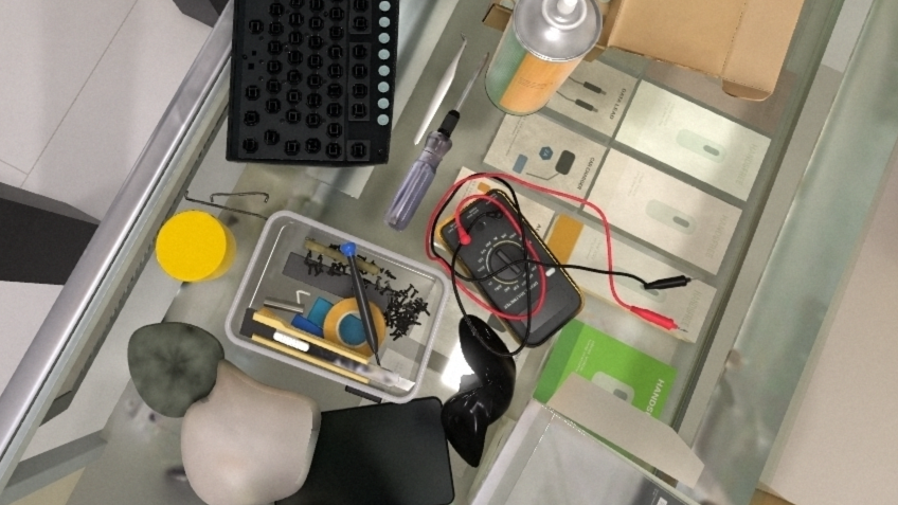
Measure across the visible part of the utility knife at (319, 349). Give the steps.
Real span ≈ 15.3 cm
Edges: (243, 320), (413, 385)
Span in the image = √((413 - 243)² + (385 - 320)²) = 182 px
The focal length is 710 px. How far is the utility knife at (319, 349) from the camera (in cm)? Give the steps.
Depth = focal length × real span / span in the image = 710 × 15.3 / 182 = 59.7 cm
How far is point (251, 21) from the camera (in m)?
0.662
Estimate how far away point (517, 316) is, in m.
0.589
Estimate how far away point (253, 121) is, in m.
0.641
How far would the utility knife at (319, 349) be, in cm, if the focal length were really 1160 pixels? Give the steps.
Depth = focal length × real span / span in the image = 1160 × 15.3 / 182 = 97.5 cm
